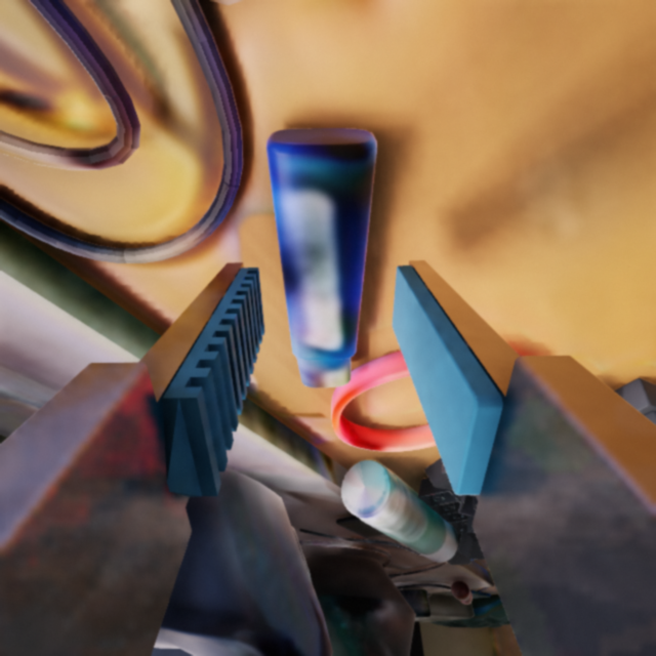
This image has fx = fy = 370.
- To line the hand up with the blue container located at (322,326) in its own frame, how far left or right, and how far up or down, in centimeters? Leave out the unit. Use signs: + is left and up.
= (+0.1, -1.2)
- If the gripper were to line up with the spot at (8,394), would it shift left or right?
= left
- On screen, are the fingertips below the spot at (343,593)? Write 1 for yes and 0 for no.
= 0
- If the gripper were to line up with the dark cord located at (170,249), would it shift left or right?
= left
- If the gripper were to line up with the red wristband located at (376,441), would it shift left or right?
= right
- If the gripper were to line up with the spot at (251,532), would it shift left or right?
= left
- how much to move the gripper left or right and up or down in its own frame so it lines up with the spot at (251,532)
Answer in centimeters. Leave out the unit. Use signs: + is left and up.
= (+3.2, -11.5)
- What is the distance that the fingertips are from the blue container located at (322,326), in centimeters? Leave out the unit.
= 1.6
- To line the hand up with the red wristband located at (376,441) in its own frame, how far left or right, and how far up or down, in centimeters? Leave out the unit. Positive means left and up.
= (-2.2, -8.4)
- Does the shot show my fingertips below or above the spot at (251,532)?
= above
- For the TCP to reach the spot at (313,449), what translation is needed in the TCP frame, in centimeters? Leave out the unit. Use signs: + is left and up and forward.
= (+0.6, -9.9, +5.1)
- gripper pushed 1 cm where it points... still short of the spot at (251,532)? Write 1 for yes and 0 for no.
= 1
